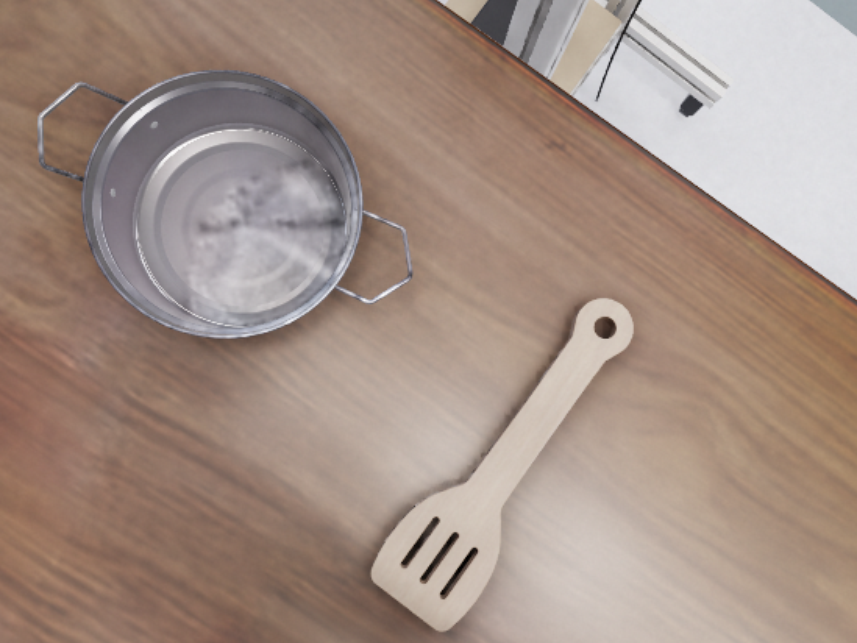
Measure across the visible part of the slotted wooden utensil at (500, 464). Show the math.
Real span ≈ 15.2 cm
Opposite edges: (405, 607), (611, 299)
Apparent span = √((611 - 405)² + (607 - 299)²) = 371 px
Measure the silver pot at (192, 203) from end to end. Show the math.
Real span ≈ 10.1 cm
Opposite edges: (98, 265), (337, 128)
Apparent span = √((337 - 98)² + (265 - 128)²) = 275 px
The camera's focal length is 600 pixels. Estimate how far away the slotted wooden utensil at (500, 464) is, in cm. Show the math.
Depth = focal length × real span / apparent span = 600 × 15.2 / 371 = 24.6 cm
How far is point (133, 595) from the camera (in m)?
0.237
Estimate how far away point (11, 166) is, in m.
0.241
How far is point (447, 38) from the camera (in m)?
0.260
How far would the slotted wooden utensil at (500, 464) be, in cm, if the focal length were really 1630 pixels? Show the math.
Depth = focal length × real span / apparent span = 1630 × 15.2 / 371 = 66.8 cm
